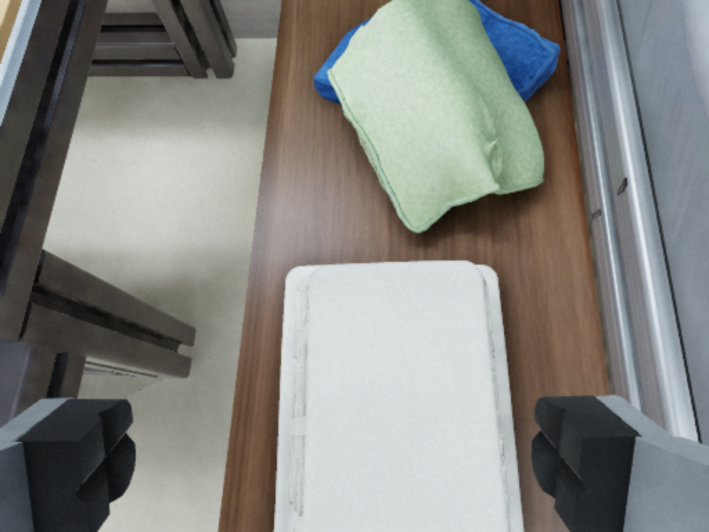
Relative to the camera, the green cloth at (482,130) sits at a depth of 0.210m.
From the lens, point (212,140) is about 0.415m away.
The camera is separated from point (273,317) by 0.227m.
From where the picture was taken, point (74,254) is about 0.386m away.
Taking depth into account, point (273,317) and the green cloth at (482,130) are 0.131m apart.
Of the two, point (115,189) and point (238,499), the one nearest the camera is point (238,499).
